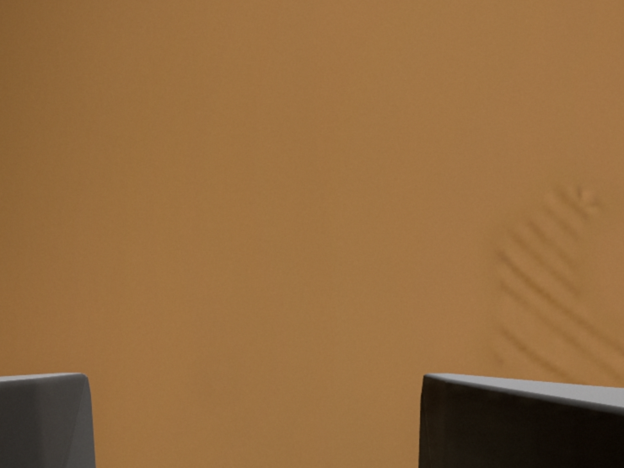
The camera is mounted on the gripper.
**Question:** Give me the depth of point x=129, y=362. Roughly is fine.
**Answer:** 0.19 m.

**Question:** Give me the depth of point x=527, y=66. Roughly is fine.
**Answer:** 0.21 m.

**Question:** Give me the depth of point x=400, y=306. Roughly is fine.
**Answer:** 0.20 m.

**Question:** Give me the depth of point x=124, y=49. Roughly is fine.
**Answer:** 0.20 m.

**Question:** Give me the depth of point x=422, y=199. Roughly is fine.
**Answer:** 0.20 m.

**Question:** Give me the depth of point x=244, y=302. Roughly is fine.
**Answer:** 0.20 m.

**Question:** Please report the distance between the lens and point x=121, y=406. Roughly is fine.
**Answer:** 0.19 m.

